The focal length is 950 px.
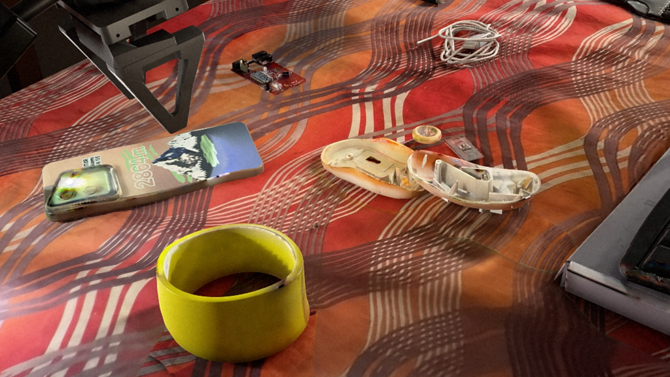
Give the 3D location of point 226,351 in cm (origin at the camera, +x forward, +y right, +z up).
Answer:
(58.4, -6.7, -10.0)

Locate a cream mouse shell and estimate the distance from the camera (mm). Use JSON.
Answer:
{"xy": [370, 160], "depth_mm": 771}

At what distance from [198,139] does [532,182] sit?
28.0 centimetres

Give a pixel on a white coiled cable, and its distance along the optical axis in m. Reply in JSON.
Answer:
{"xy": [487, 35], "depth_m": 0.906}

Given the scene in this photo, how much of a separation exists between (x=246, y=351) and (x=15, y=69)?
6.113 ft

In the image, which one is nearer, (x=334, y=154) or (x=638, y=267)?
(x=638, y=267)

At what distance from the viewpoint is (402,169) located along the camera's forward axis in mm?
755

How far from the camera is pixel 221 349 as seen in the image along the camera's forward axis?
22.97 inches

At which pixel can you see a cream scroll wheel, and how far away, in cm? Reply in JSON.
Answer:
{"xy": [429, 132], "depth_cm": 78.4}

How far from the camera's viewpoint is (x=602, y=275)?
602 millimetres

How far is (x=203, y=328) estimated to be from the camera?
578 mm

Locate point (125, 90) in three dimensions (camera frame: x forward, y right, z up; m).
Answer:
(0.750, -0.165, 0.077)

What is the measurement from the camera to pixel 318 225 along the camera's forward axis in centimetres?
70.3

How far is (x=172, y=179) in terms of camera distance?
753 millimetres

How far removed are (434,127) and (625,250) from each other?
220mm

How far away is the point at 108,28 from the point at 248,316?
21.3 cm

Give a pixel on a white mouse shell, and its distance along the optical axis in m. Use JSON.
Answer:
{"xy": [504, 190], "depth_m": 0.712}

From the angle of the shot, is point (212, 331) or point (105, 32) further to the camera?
point (105, 32)

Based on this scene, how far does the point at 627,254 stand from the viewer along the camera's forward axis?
0.594 meters

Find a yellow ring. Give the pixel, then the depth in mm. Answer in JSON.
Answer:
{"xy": [211, 332], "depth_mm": 578}

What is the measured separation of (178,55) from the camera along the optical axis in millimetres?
657

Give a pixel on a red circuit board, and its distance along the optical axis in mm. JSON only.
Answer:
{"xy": [269, 75], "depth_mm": 900}

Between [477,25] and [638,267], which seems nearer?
[638,267]
